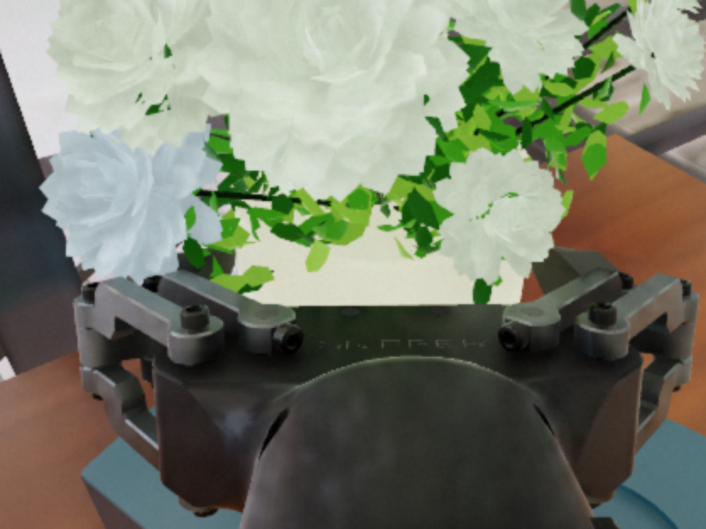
1. Depth to point <370, 448>, please. Answer in inches.
3.0 inches
2. In three-dimensional space, how far apart are point <593, 103> and point <352, 158>, in inches?
4.2 inches
3. Work out how far point <367, 365> is from the camera's viewpoint. Answer in inches.
3.8 inches
